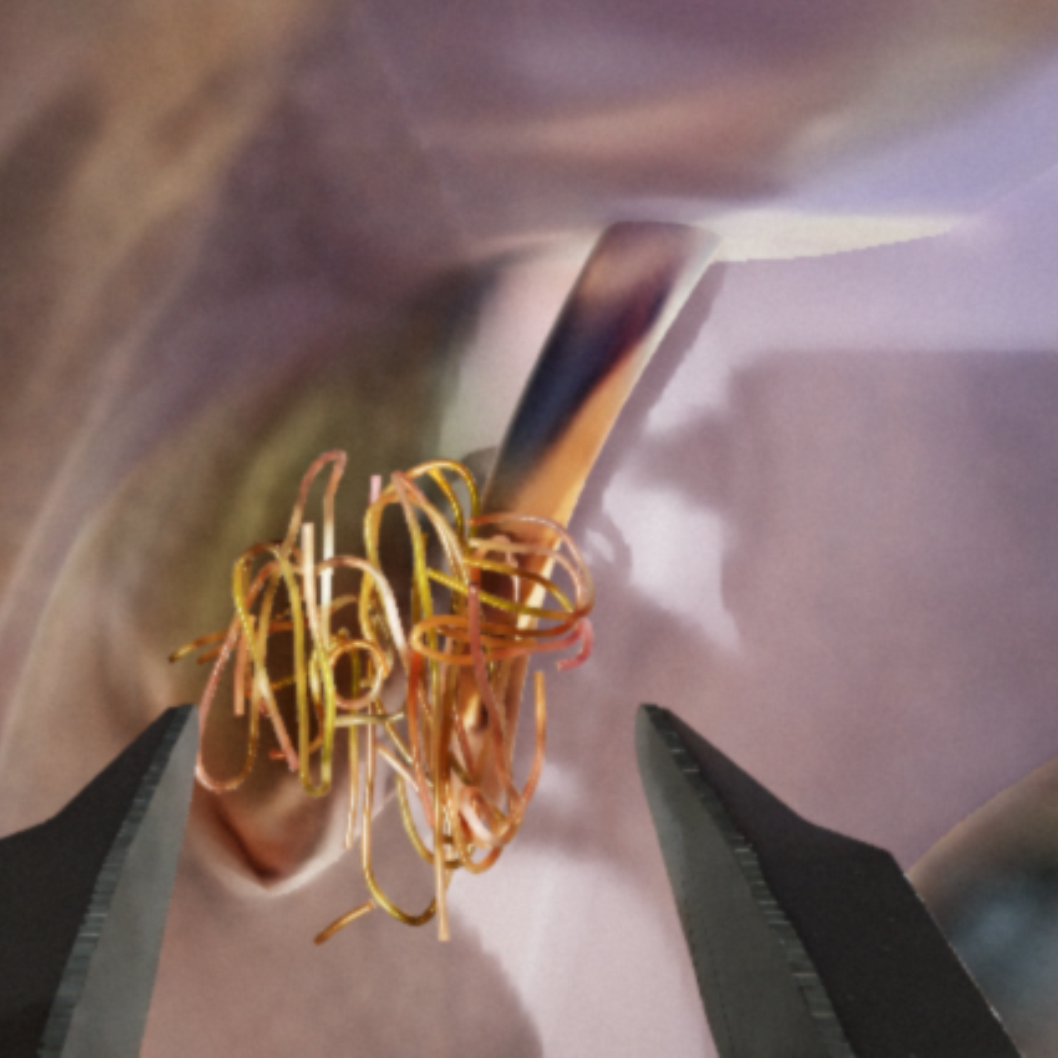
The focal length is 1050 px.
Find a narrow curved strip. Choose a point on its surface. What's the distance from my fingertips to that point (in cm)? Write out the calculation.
Where the fingertips would meet: pixel (416, 718), depth ≈ 12.7 cm
Narrow curved strip: pixel (566, 369), depth ≈ 18.7 cm
Ahead = object depth - fingertip depth = 18.7 - 12.7 = 6.0 cm
Right of the fingertips ≈ 2.9 cm
Down from the fingertips ≈ -4.7 cm
Straight-line distance = √(ahead² + right² + down²) = √(6.0² + 2.9² + (-4.7)²) = 8.2 cm
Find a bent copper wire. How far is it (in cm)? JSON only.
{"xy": [586, 633], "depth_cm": 20.2}
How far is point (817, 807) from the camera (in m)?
0.158
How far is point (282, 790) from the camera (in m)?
0.217
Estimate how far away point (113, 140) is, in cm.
12.9
